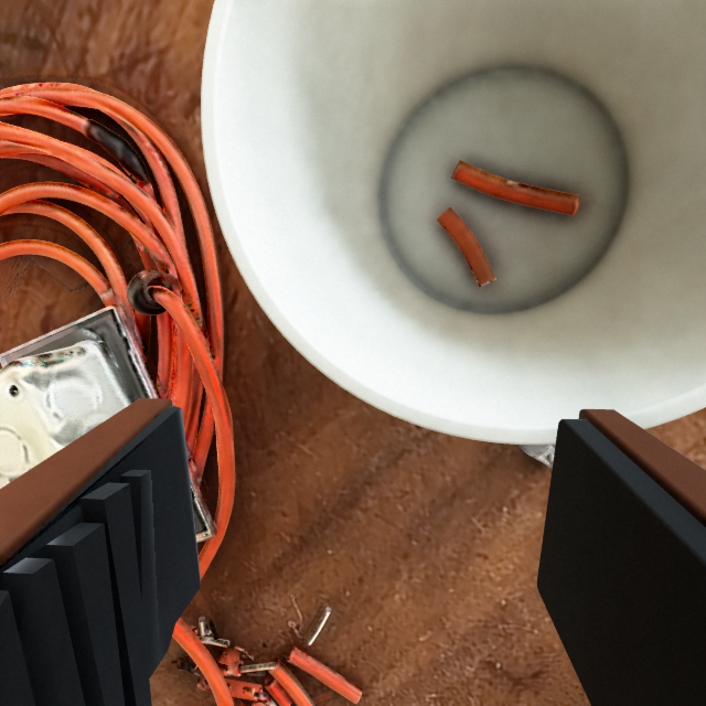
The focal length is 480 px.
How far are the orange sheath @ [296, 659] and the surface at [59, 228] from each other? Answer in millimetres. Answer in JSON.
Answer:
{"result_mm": 267}
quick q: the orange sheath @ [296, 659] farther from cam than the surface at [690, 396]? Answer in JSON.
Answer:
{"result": true}
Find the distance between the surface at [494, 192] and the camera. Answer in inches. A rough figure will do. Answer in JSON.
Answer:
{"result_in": 8}
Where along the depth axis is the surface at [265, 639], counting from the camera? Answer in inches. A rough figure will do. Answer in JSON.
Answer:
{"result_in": 11}
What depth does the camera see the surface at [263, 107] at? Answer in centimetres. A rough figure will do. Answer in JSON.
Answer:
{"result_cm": 12}
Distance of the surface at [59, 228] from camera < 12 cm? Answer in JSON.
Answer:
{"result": false}
